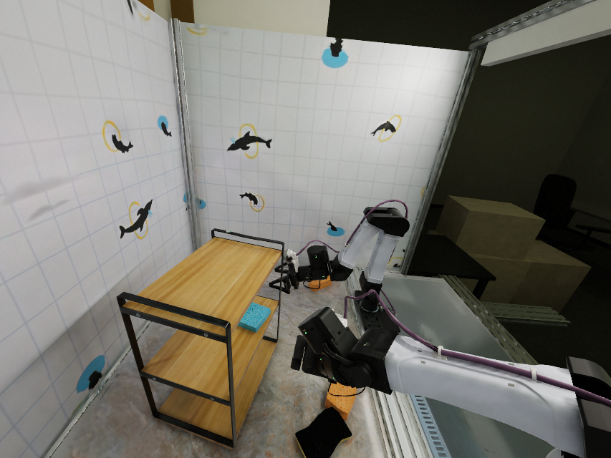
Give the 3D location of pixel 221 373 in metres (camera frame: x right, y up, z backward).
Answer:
(-0.172, -0.295, -0.495)

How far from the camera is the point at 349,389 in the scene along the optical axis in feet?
2.12

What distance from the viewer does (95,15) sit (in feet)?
1.73

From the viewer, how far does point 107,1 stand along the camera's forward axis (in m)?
0.56

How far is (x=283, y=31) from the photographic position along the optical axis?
100.8cm

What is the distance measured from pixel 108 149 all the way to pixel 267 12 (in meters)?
0.85

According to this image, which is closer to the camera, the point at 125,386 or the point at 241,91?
the point at 125,386

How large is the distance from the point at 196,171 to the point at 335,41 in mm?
731

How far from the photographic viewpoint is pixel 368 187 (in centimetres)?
108.5

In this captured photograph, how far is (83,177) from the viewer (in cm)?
53.4

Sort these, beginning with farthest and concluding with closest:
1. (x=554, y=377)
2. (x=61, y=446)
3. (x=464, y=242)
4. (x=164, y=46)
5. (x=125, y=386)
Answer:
(x=464, y=242) → (x=164, y=46) → (x=125, y=386) → (x=61, y=446) → (x=554, y=377)

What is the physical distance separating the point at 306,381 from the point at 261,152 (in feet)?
2.75

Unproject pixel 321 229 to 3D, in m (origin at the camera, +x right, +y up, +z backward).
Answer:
(0.078, 0.000, -1.168)

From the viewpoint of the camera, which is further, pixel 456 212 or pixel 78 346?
pixel 456 212

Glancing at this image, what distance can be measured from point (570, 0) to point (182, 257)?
1399mm

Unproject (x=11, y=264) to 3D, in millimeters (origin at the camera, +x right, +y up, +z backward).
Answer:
(-512, -61, -406)

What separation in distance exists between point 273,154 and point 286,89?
0.810 ft

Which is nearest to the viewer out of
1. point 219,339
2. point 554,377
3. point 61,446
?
point 554,377

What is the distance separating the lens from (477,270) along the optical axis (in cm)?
134.2

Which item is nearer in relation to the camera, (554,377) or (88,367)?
(554,377)

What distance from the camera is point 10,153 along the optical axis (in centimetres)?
38.9

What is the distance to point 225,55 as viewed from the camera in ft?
2.86

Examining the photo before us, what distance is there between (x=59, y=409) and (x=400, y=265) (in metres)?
1.28
